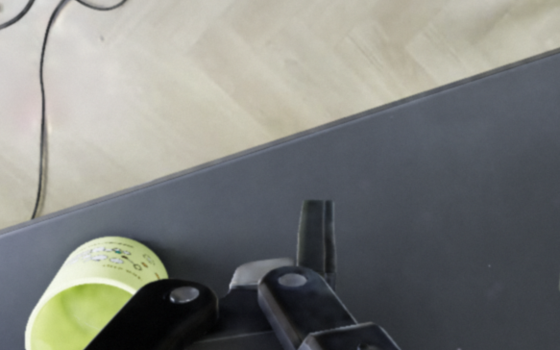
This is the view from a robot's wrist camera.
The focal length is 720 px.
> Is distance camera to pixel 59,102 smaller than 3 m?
yes
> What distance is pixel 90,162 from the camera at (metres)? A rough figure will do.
1.26
